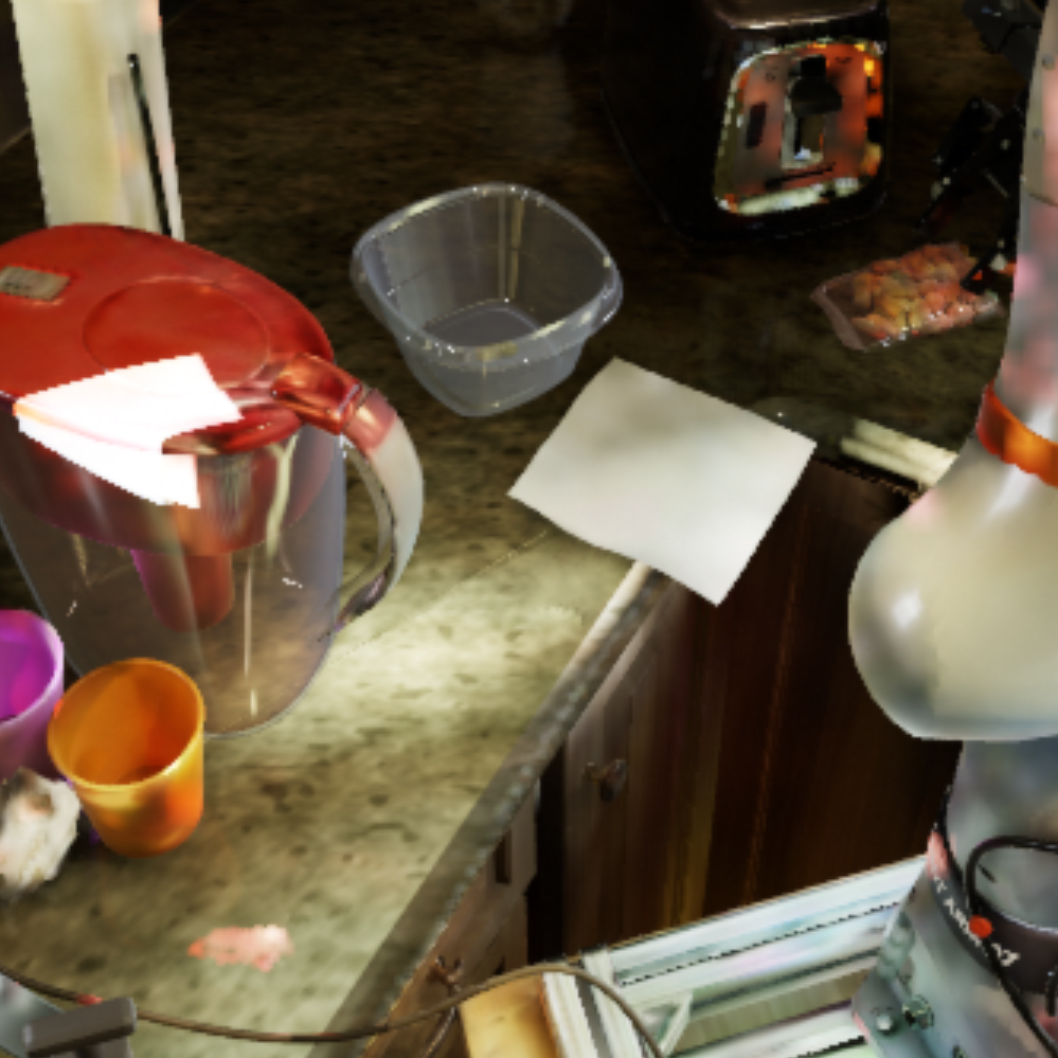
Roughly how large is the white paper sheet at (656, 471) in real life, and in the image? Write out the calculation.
Physical size ~ 15.8 cm
Edges: (559, 425), (768, 524)
Size in pixels = sqrt((768 - 559)**2 + (524 - 425)**2) = 231 px
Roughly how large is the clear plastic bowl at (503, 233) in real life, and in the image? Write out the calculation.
Physical size ~ 15.7 cm
Edges: (430, 197), (558, 381)
Size in pixels = sqrt((558 - 430)**2 + (381 - 197)**2) = 224 px
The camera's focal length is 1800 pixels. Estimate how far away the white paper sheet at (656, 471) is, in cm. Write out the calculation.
Distance from the camera = focal length * physical size / size in pixels = 1800 * 15.8 / 231 = 123.1 cm
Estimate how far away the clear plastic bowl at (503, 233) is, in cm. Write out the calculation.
Distance from the camera = focal length * physical size / size in pixels = 1800 * 15.7 / 224 = 126.2 cm
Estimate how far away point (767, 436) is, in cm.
123.0
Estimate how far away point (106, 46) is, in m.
1.069
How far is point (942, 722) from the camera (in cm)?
75.8
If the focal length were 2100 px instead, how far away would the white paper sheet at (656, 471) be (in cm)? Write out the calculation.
Distance from the camera = focal length * physical size / size in pixels = 2100 * 15.8 / 231 = 143.6 cm
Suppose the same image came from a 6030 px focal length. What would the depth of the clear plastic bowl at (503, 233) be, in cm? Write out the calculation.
Distance from the camera = focal length * physical size / size in pixels = 6030 * 15.7 / 224 = 422.6 cm
